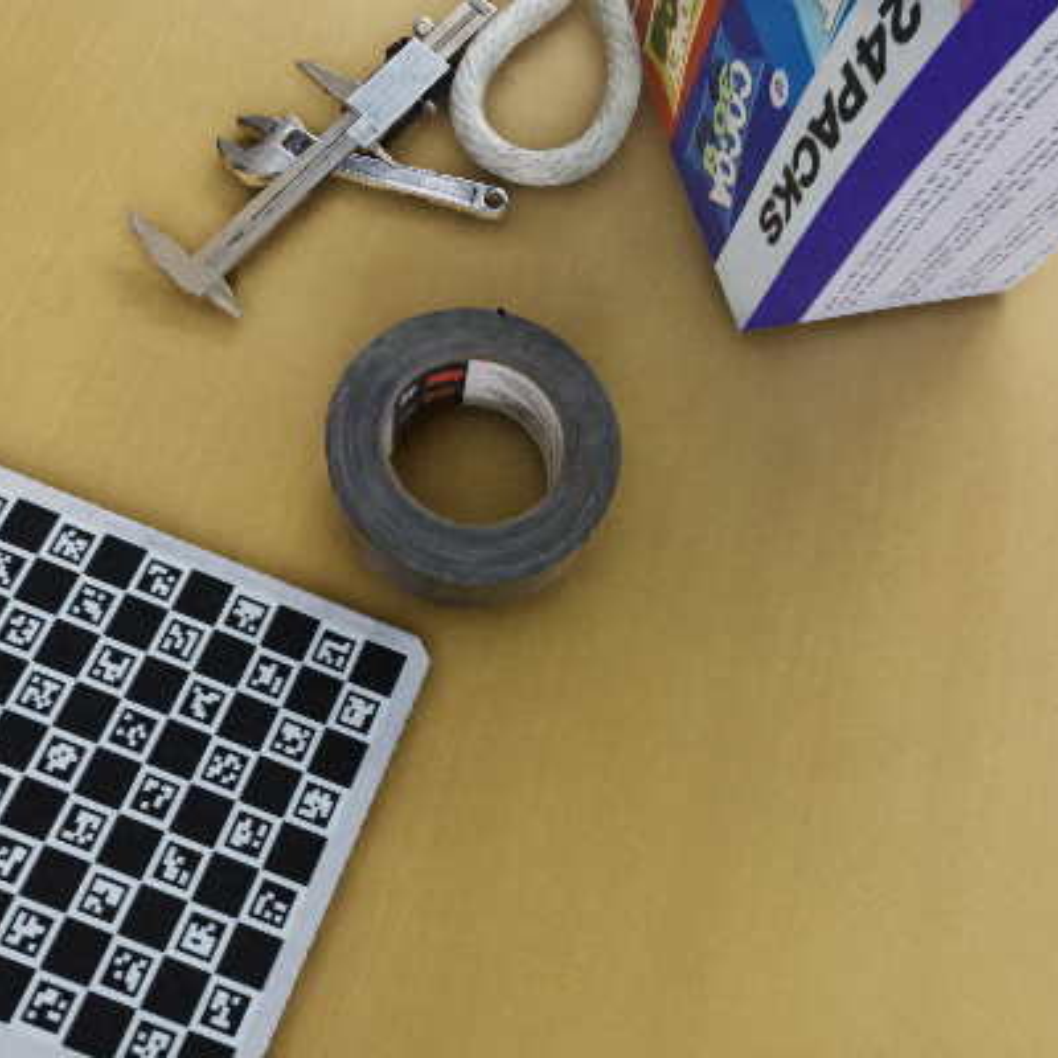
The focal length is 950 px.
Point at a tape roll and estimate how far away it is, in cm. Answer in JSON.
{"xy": [495, 361], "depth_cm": 41.5}
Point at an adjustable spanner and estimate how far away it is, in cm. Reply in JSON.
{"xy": [474, 194], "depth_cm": 48.8}
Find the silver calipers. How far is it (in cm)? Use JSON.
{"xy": [395, 93], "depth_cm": 48.9}
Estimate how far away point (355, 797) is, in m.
0.39
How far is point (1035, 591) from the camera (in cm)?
47.2
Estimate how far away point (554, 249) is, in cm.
49.2
